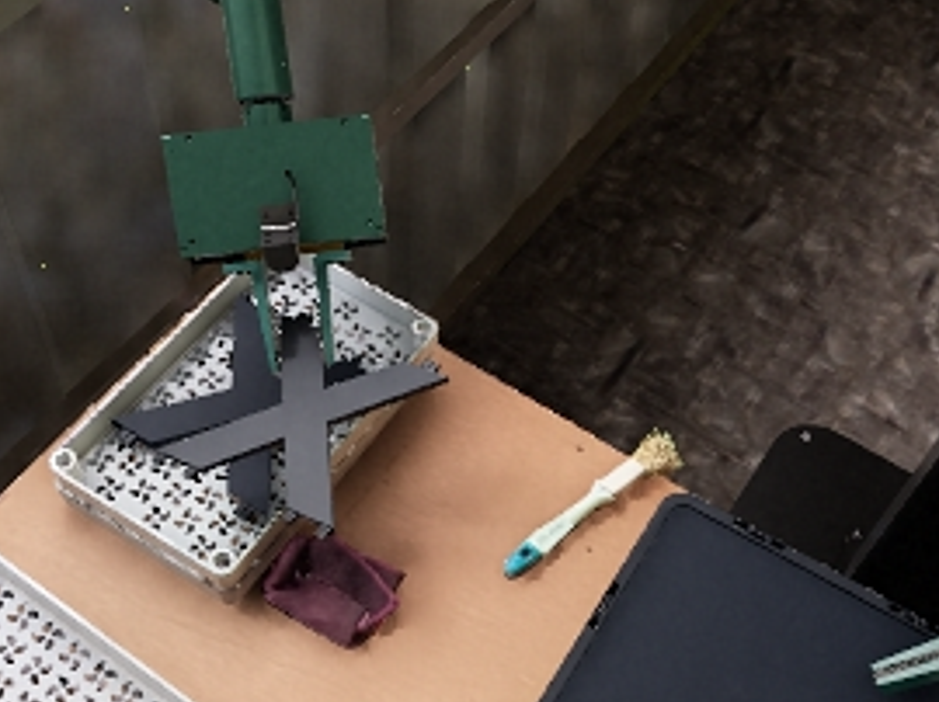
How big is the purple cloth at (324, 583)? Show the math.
Physical span ≈ 9.4 cm
Edges: (278, 557), (385, 617)
Span in pixels = sqrt((385 - 278)^2 + (617 - 557)^2) = 123 px
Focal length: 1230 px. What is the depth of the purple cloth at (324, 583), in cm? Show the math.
Distance = focal length * physical span / span in pixels = 1230 * 9.4 / 123 = 94.0 cm
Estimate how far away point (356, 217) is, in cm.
90.6
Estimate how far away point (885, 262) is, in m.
2.334
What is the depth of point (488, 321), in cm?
217.1
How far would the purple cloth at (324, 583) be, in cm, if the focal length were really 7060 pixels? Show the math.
Distance = focal length * physical span / span in pixels = 7060 * 9.4 / 123 = 539.5 cm
